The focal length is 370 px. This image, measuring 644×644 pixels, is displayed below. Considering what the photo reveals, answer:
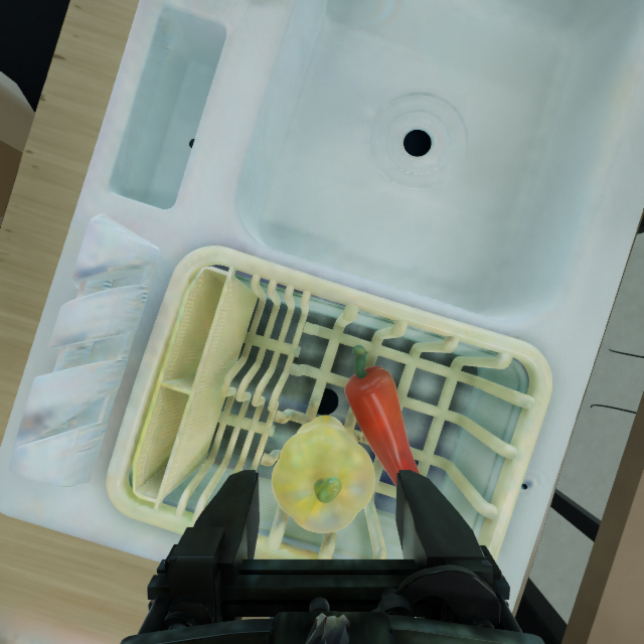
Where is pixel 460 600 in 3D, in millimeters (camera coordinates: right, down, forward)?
(34, 69, 93)

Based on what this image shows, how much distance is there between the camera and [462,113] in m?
0.24

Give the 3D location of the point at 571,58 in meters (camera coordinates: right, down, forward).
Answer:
(0.155, -0.164, 0.232)

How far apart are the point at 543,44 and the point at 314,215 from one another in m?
0.18

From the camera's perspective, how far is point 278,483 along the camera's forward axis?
0.17 meters

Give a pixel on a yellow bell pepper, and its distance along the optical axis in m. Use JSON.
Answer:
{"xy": [321, 449], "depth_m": 0.165}

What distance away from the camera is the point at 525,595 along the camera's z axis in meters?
0.42

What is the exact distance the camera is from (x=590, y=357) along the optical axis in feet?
0.59

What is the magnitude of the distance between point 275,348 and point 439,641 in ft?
0.48

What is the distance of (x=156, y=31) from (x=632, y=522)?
0.45m

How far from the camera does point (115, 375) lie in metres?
0.17

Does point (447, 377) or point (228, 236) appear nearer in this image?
point (228, 236)

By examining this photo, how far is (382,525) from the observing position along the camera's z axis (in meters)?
0.22

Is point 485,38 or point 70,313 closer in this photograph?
point 70,313

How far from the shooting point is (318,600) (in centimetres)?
9.3

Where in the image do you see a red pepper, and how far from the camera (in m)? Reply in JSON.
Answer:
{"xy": [392, 448], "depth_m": 0.201}

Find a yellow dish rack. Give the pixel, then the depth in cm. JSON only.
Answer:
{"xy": [198, 350], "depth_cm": 19.6}

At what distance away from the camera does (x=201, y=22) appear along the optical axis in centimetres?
18.0

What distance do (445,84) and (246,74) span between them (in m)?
0.13
